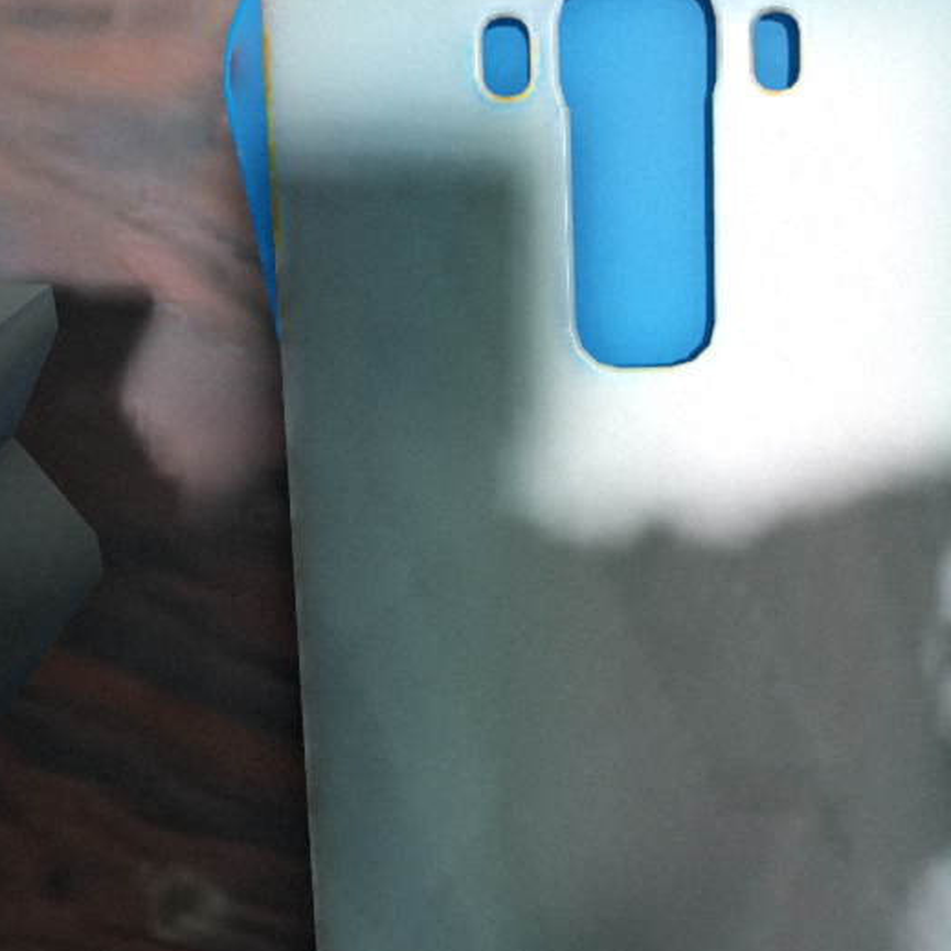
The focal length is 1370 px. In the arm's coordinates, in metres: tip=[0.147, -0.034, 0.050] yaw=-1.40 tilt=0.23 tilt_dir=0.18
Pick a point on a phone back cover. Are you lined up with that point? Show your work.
Phone back cover: at (682, 634)
Where the gripper would land: (642, 322)
Offset right in the image ≈ 0.003 m
Offset up in the image ≈ -0.029 m
Image right, in the arm's axes = (cos(yaw), sin(yaw)) = (cos(-1.40), sin(-1.40)) = (0.170, -0.985)
Image up, in the arm's axes = (-sin(yaw), cos(yaw)) = (0.985, 0.170)
Move = offset right × image right + offset up × image up = 0.003 × (0.170, -0.985) + (-0.029) × (0.985, 0.170) = (-0.028, -0.008) m
Goal = tip + move = (0.147, -0.034) + (-0.028, -0.008) = (0.119, -0.042) m
Length of the move = √((-0.028)² + (-0.008)²) = 0.029 m
Lined up (within 0.02 m)? 0.029 ≥ 0.02, so no
